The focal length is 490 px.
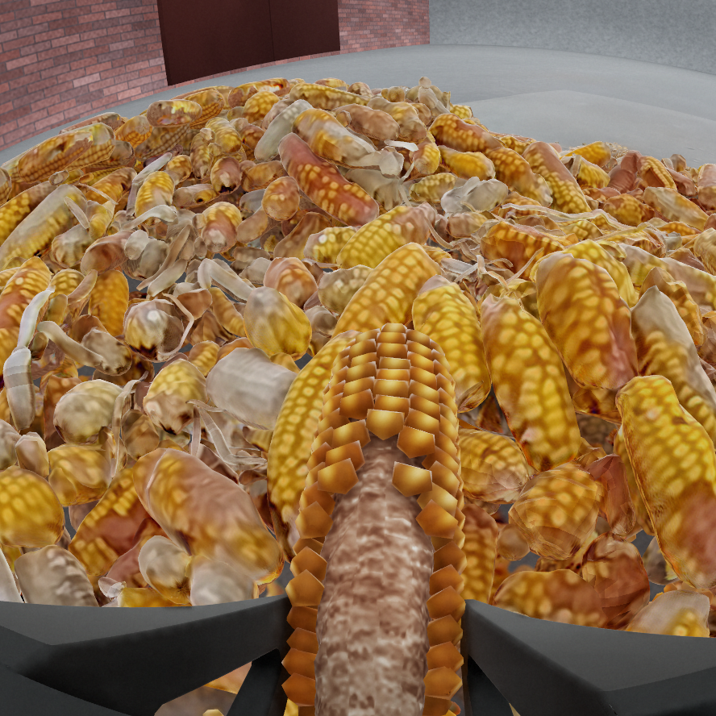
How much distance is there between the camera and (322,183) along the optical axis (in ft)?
1.20

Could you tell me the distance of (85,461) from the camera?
20.2cm

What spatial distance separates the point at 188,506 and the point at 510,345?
0.453 feet

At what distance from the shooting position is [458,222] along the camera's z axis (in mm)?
327

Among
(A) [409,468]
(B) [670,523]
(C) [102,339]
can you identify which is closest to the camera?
(A) [409,468]

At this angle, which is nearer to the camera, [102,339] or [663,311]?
[663,311]

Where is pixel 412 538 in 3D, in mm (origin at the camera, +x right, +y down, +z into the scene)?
(10, 36, 93)

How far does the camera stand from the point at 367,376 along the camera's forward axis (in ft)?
0.41

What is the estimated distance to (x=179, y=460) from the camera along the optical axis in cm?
17.3

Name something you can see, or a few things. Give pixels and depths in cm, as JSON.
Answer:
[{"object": "yellow corn ear", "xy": [648, 413], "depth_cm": 14.2}, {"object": "orange corn ear", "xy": [580, 299], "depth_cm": 18.3}, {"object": "partly shelled corn cob", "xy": [358, 493], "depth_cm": 10.2}, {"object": "golden corn ear", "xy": [549, 440], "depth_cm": 18.4}]

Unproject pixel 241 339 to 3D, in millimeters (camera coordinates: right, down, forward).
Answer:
(-70, -10, 288)

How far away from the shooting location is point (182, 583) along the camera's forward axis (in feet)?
0.52

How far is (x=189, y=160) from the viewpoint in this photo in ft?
1.50

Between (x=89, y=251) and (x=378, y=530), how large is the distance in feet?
1.04

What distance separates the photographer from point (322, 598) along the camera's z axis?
0.09 m

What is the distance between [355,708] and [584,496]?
0.365 ft

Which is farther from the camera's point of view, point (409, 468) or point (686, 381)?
point (686, 381)

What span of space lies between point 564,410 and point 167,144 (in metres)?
0.46
